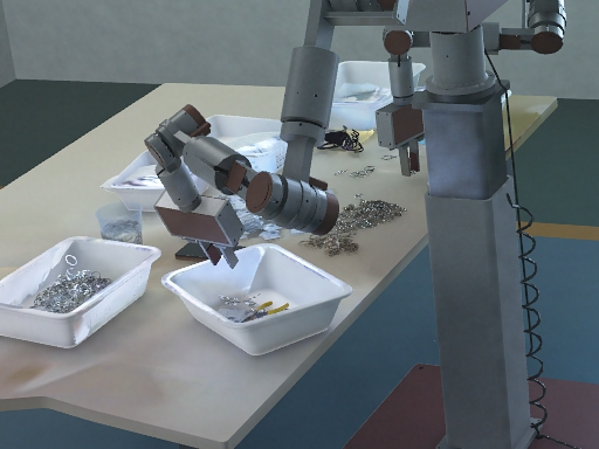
Judging by eye, the spot at pixel x=18, y=292 is 3.55 m from the camera.
Between the translucent cylinder container seen at x=126, y=222 and the black hair clip seen at x=338, y=140, the more distant from the lens is the black hair clip.
Seen from the camera, the spot at pixel x=147, y=153 lies at a depth of 4.15 m.
Judging by eye, the spot at pixel x=363, y=322 is 5.04 m from the camera.
From the viewpoint of this photo, the spot at pixel x=291, y=311 is 3.20 m away.
As for the spot at pixel x=414, y=275 and the spot at pixel x=201, y=384, the farther away is the spot at pixel x=414, y=275.
From the viewpoint of this photo, the spot at pixel x=355, y=130 is 4.34 m away.
The vector from the translucent cylinder container seen at x=126, y=222 to the spot at pixel x=18, y=292 has a length of 0.27 m.
